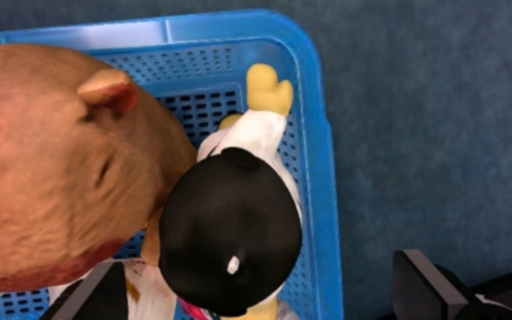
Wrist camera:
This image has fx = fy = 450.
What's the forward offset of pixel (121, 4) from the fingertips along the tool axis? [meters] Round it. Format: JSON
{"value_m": 0.22}

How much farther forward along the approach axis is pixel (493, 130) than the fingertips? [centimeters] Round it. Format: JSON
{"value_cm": 25}

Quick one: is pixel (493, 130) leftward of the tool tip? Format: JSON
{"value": false}

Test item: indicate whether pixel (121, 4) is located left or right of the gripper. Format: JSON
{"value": "left"}

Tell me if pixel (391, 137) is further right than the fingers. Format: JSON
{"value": true}

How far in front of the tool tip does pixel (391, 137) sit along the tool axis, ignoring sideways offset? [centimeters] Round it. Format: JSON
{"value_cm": 24}

